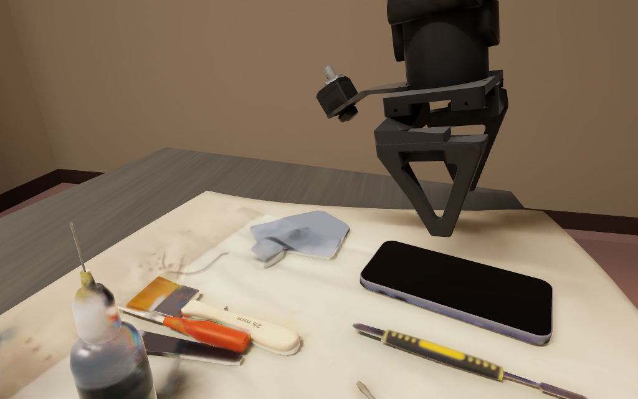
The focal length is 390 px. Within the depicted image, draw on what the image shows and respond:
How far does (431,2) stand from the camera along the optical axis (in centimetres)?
24.0

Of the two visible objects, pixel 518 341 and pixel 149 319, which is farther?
pixel 149 319

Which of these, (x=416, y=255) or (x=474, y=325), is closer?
(x=474, y=325)

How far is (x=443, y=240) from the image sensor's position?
0.42 meters

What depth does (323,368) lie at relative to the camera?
271mm

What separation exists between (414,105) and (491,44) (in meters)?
0.06

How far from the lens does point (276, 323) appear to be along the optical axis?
1.019 ft

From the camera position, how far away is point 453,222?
0.27 m

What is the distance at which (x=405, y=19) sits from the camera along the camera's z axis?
10.07 inches

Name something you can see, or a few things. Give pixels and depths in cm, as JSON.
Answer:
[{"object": "dark grey flat bar", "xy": [155, 341], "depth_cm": 28.6}, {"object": "needle-tip bottle", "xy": [100, 355], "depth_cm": 19.2}, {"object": "flat blue-grey slab", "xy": [280, 237], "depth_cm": 42.1}, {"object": "cream handled flat brush", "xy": [169, 295], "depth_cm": 32.9}]

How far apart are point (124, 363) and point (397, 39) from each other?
0.26 metres

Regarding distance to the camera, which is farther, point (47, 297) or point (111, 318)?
point (47, 297)

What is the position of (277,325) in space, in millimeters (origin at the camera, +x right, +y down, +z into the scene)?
(-32, 96, 300)

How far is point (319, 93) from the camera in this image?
0.33 metres

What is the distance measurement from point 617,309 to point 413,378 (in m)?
0.20

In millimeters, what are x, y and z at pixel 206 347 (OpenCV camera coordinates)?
(-81, 106, 281)

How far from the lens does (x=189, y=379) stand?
10.33 inches

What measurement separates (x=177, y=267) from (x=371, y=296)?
0.19 metres
